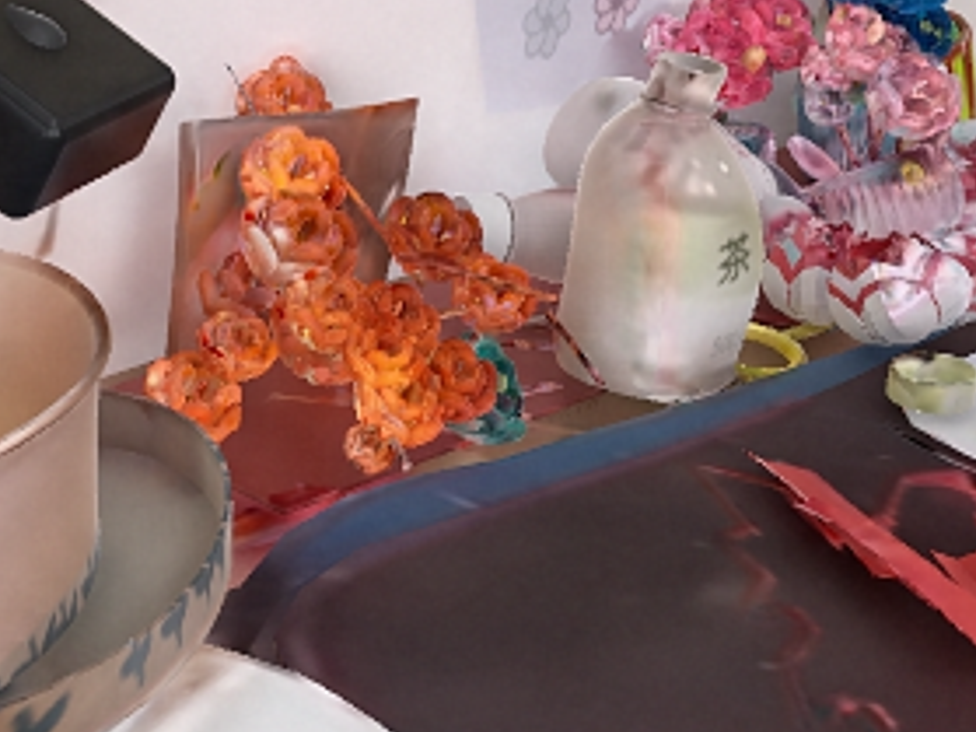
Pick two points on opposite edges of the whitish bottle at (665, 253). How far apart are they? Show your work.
Physical size ≈ 13.0 cm
Edges: (643, 398), (697, 56)
Apparent size = √((697 − 643)² + (398 − 56)²) = 346 px
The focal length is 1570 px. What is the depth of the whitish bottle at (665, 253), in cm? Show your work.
Depth = focal length × physical size / apparent size = 1570 × 13.0 / 346 = 59.0 cm
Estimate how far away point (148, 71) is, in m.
0.288
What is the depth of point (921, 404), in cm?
55.7
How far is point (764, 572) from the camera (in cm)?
45.1
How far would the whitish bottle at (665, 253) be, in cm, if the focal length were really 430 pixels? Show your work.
Depth = focal length × physical size / apparent size = 430 × 13.0 / 346 = 16.2 cm
